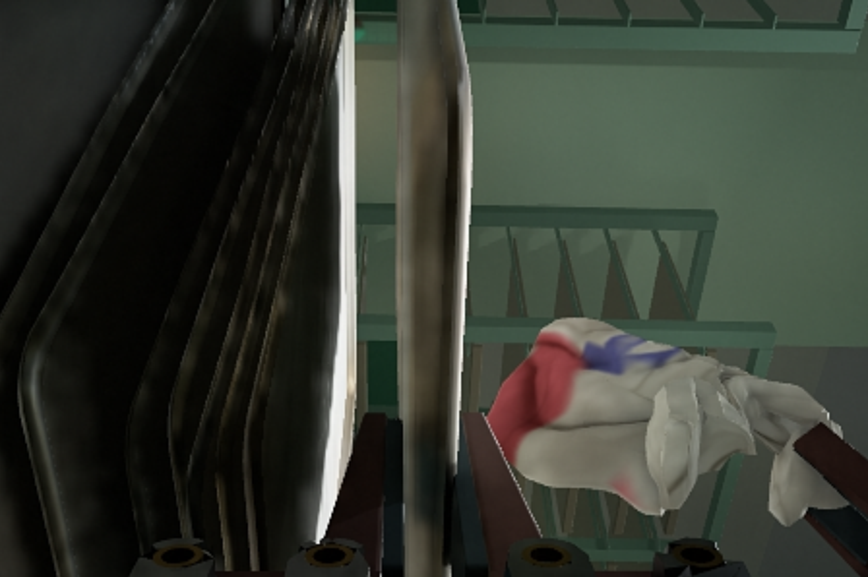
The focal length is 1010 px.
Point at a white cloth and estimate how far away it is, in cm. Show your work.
Position in the image: (603, 409)
Edge pixels: (505, 381), (834, 488)
Size in the image = sqrt((834 - 505)^2 + (488 - 381)^2) = 346 px
Actual size ≈ 17.5 cm
Depth = focal length * actual size / size in the image = 1010 * 17.5 / 346 = 51.1 cm
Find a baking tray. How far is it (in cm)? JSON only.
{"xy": [305, 359], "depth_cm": 42.3}
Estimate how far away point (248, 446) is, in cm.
25.0
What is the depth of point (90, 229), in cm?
24.7
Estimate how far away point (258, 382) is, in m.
0.265
